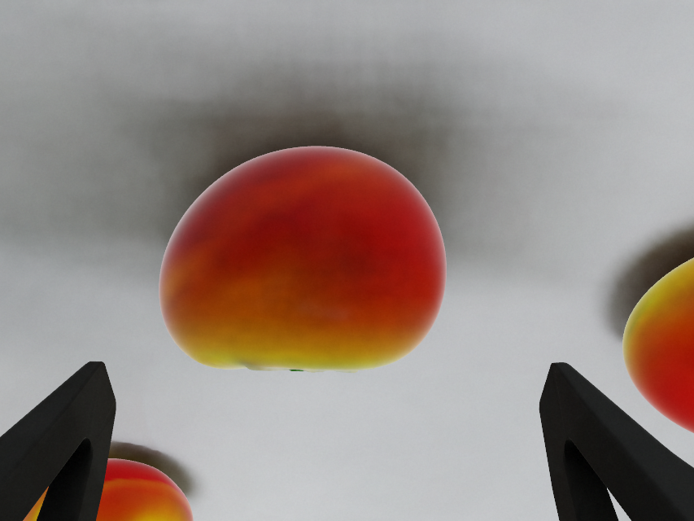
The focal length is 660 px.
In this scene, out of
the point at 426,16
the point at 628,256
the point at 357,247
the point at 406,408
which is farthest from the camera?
the point at 406,408

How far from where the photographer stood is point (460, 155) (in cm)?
19.1

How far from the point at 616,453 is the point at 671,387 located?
109 mm

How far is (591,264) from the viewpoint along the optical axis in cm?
22.3

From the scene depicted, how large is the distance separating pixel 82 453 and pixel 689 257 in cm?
19.6

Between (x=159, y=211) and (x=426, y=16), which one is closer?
(x=426, y=16)

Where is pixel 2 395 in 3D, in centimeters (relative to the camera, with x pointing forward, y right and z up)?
(26.4, -14.1, -5.5)

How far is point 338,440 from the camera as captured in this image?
11.62 inches

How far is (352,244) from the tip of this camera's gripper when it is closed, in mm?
29

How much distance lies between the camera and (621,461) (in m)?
0.103

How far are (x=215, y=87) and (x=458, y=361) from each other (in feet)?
0.472

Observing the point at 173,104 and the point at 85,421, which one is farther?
the point at 173,104

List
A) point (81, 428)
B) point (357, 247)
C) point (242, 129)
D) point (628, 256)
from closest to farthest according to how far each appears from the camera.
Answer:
point (81, 428) → point (357, 247) → point (242, 129) → point (628, 256)

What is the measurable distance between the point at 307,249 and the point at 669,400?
5.18 inches

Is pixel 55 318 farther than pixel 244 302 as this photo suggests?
Yes

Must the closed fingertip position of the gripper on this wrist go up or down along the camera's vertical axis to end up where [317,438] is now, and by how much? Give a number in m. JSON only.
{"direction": "down", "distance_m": 0.055}

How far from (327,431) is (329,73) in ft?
0.565

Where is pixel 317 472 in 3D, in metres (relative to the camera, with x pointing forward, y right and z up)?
(0.314, -0.014, -0.102)

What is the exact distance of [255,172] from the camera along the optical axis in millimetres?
154

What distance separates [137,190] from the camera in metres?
0.195

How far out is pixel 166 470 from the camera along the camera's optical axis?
1.015 ft

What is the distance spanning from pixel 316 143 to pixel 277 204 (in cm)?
4.8

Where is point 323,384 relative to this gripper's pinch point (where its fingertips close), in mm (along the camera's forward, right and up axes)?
(130, -6, -25)

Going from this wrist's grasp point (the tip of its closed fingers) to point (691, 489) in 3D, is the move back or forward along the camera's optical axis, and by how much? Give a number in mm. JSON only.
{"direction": "back", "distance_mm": 43}

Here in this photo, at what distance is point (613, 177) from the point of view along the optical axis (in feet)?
0.650

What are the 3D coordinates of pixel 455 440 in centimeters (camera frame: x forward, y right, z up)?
(29.8, 4.9, -8.1)

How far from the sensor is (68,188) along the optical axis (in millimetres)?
194
